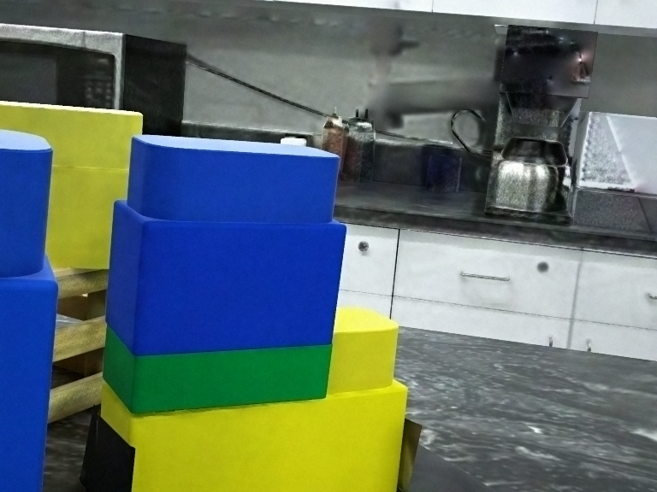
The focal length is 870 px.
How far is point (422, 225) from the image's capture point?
6.315 ft

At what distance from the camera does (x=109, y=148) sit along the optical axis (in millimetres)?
321

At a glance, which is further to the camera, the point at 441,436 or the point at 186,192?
the point at 441,436

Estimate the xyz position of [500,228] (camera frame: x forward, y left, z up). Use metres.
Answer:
(1.894, -0.374, 0.038)

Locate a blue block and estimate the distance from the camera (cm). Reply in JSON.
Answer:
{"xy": [277, 269], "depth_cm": 25.4}

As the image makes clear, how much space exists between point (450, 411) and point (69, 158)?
19.2 cm

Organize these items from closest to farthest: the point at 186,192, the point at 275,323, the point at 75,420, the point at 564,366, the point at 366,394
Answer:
the point at 186,192 → the point at 275,323 → the point at 366,394 → the point at 75,420 → the point at 564,366

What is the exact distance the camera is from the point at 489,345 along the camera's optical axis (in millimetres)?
491

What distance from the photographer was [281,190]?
0.820 ft

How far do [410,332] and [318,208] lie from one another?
25.7 cm

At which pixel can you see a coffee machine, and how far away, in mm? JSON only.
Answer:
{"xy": [547, 103], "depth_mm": 1995}

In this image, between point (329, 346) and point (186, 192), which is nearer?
point (186, 192)

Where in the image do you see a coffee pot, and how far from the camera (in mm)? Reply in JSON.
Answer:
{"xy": [522, 169], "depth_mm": 2009}

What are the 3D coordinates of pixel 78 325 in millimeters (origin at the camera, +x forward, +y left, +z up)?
(334, 96, -31)

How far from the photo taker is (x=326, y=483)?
0.28m

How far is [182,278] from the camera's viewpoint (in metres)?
0.24

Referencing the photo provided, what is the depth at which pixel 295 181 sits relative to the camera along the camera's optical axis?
0.25 m

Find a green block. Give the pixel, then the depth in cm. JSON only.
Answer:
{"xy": [298, 383], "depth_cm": 26.8}

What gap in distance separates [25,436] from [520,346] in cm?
38.9

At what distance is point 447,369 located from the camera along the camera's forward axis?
440 millimetres

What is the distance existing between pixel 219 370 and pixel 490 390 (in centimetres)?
19.7
